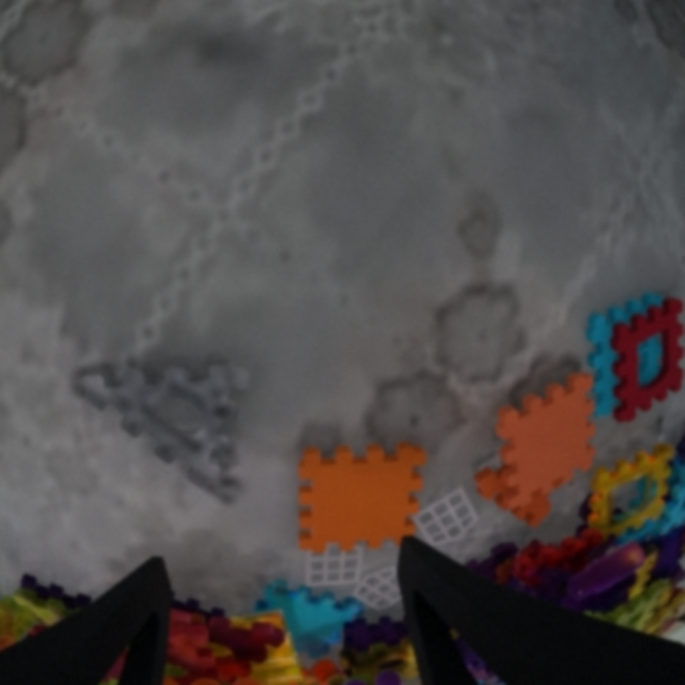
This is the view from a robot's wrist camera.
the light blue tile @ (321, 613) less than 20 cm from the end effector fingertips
Yes
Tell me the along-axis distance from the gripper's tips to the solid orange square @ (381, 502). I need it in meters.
About 0.047 m
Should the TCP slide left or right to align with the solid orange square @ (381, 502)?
Right
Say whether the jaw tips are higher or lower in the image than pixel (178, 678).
Higher
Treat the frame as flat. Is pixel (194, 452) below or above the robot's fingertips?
Above
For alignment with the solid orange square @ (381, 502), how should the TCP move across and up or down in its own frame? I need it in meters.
0.038 m right, 0.014 m down
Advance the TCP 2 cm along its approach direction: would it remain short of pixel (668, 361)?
Yes
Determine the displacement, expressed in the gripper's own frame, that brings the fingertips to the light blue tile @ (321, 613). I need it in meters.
0.018 m right, 0.081 m down, 0.051 m forward
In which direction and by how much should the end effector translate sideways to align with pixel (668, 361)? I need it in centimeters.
17.2 cm right
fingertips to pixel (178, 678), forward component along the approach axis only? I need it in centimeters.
About 1.0 cm
